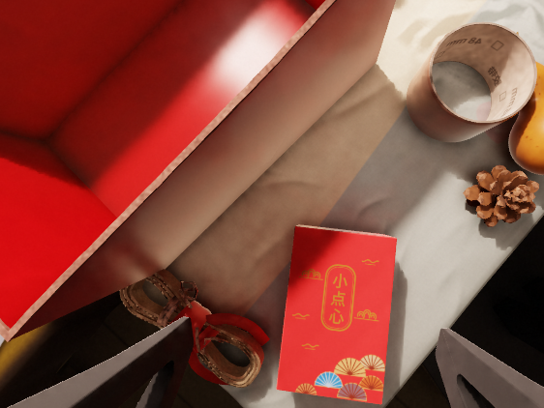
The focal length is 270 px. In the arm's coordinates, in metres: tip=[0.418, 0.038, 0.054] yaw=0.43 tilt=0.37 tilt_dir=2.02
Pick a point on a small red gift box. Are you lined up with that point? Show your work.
Small red gift box: pixel (348, 357)
Spot straight below the gripper: (313, 279)
Offset right in the picture ~ 0.028 m
Offset up in the picture ~ -0.055 m
Picture right, in the arm's axes = (cos(yaw), sin(yaw)) = (cos(0.43), sin(0.43)) = (0.909, 0.417)
Picture up, in the arm's axes = (-sin(yaw), cos(yaw)) = (-0.417, 0.909)
Move = offset right * picture right + offset up * picture up = 0.028 * (0.909, 0.417) + (-0.055) * (-0.417, 0.909) = (0.048, -0.038) m
New position = tip + move = (0.418, 0.038) + (0.048, -0.038) = (0.466, 0.000) m
Length of the move = sqrt(0.048**2 + (-0.038)**2) = 0.061 m
Lined up (within 0.02 m)? 0.061 >= 0.02, so no
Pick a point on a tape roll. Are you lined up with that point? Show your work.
Tape roll: pixel (495, 51)
Spot straight below the gripper: (313, 279)
Offset right in the picture ~ 0.143 m
Offset up in the picture ~ 0.186 m
Picture right, in the arm's axes = (cos(yaw), sin(yaw)) = (cos(0.43), sin(0.43)) = (0.909, 0.417)
Picture up, in the arm's axes = (-sin(yaw), cos(yaw)) = (-0.417, 0.909)
Move = offset right * picture right + offset up * picture up = 0.143 * (0.909, 0.417) + 0.186 * (-0.417, 0.909) = (0.052, 0.229) m
New position = tip + move = (0.418, 0.038) + (0.052, 0.229) = (0.470, 0.267) m
Length of the move = sqrt(0.052**2 + 0.229**2) = 0.235 m
Lined up (within 0.02 m)? 0.235 >= 0.02, so no
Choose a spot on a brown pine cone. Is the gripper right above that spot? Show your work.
Brown pine cone: pixel (501, 194)
Spot straight below the gripper: (313, 279)
Offset right in the picture ~ 0.148 m
Offset up in the picture ~ 0.069 m
Picture right, in the arm's axes = (cos(yaw), sin(yaw)) = (cos(0.43), sin(0.43)) = (0.909, 0.417)
Picture up, in the arm's axes = (-sin(yaw), cos(yaw)) = (-0.417, 0.909)
Move = offset right * picture right + offset up * picture up = 0.148 * (0.909, 0.417) + 0.069 * (-0.417, 0.909) = (0.106, 0.124) m
New position = tip + move = (0.418, 0.038) + (0.106, 0.124) = (0.524, 0.162) m
Length of the move = sqrt(0.106**2 + 0.124**2) = 0.163 m
Lined up (within 0.02 m)? 0.163 >= 0.02, so no
